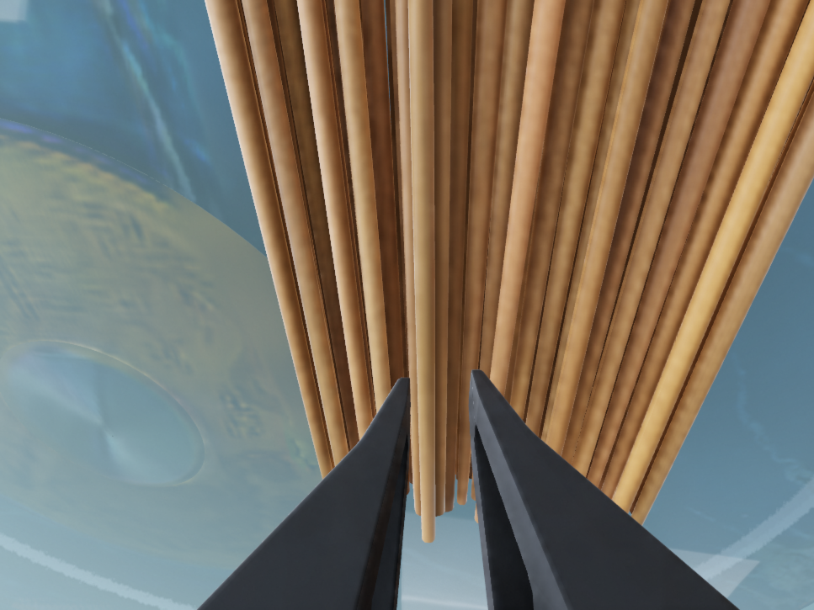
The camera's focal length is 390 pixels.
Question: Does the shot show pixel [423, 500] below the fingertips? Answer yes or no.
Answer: Yes.

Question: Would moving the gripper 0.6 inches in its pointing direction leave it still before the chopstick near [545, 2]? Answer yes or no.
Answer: yes

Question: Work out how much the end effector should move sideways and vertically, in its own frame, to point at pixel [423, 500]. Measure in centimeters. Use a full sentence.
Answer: To line the gripper up with pixel [423, 500] in its own frame, it should move 1 centimeter left and 9 centimeters down.

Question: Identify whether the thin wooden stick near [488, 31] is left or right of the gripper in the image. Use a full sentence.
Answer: To grasp the thin wooden stick near [488, 31], the jaws have to slide right.

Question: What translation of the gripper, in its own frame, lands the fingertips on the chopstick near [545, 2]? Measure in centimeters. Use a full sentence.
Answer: The TCP reaches the chopstick near [545, 2] after a tool-frame translation of 2 centimeters right, 9 centimeters up and 3 centimeters forward.

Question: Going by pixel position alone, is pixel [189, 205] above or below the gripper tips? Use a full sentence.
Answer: Pixel [189, 205] appears above the gripper tips in the photo.

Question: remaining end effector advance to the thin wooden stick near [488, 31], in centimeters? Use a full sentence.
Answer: Along the gripper's pointing direction, the thin wooden stick near [488, 31] lies ahead of the fingertips by 3 centimeters.

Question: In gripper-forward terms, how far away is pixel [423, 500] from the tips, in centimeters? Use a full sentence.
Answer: The approach depth from the fingertips to pixel [423, 500] is about 2 centimeters.

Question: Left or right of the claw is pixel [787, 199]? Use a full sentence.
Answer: In this image, pixel [787, 199] sits on the gripper's right.

